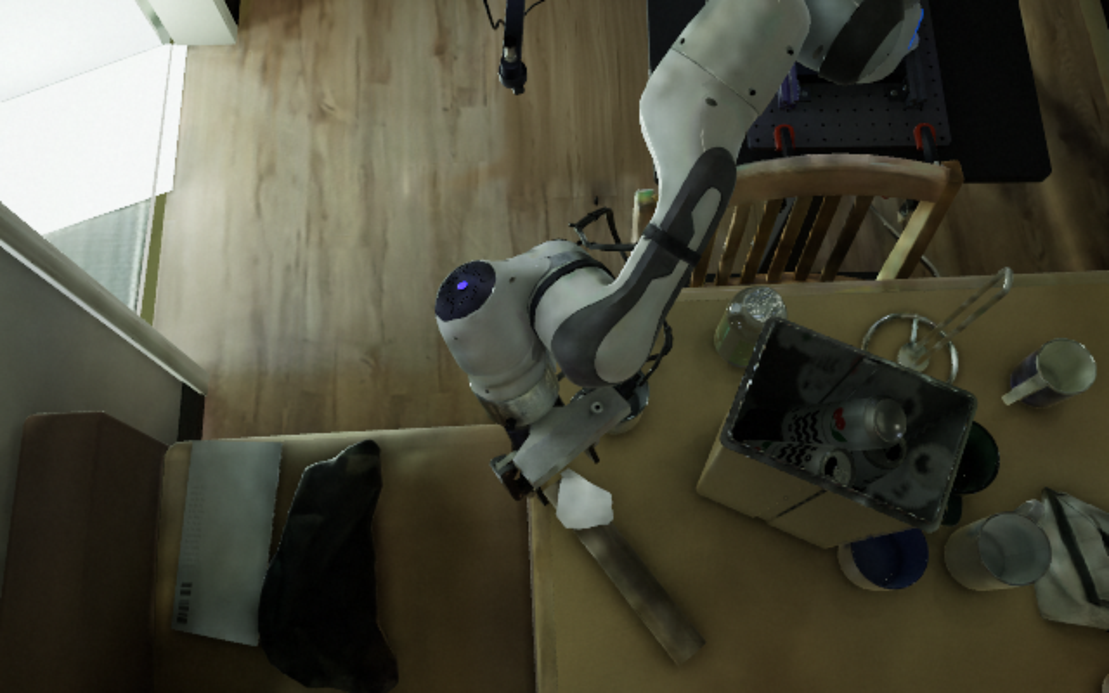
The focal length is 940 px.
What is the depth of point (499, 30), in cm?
243.2
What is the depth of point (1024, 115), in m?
1.451
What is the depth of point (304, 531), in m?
1.496
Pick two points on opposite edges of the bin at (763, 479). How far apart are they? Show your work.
Real span ~ 22.7 cm
Edges: (731, 403), (950, 491)
Apparent span = sqrt((950 - 731)**2 + (491 - 403)**2) = 236 px
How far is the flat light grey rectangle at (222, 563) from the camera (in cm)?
151.1
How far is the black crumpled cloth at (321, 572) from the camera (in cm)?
146.0
